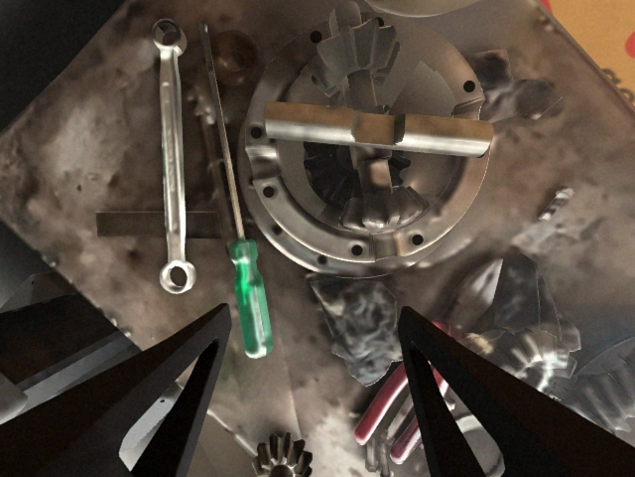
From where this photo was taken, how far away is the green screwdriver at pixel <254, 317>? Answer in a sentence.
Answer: The distance between the lens and the green screwdriver at pixel <254, 317> is 21.9 centimeters.
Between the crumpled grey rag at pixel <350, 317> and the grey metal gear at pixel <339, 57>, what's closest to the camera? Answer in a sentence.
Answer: Of the crumpled grey rag at pixel <350, 317> and the grey metal gear at pixel <339, 57>, the lower depth value goes to the grey metal gear.
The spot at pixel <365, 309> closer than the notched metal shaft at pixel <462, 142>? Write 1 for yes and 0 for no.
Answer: 0
